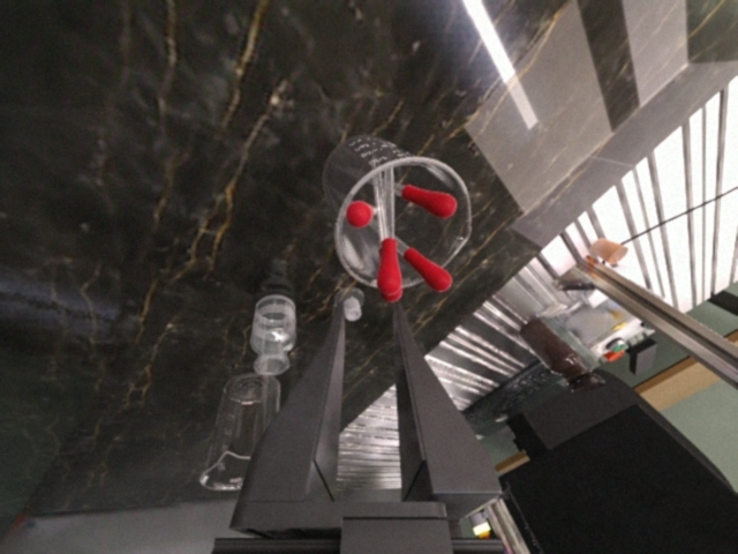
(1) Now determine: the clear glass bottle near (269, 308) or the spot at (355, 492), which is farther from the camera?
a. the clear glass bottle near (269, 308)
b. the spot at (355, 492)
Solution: b
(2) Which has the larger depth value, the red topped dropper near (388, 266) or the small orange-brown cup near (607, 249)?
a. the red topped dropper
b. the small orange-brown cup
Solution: b
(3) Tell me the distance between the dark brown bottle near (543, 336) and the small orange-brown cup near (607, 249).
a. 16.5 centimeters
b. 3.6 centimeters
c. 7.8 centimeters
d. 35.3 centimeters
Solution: a
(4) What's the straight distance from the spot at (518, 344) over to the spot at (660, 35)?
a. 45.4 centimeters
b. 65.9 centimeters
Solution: a
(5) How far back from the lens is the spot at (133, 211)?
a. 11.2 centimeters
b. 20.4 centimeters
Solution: b
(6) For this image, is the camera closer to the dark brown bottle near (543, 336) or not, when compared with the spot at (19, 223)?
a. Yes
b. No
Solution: b
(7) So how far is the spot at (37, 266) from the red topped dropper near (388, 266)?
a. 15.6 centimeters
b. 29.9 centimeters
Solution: b
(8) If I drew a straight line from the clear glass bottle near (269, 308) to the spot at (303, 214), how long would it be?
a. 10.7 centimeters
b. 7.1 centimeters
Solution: a
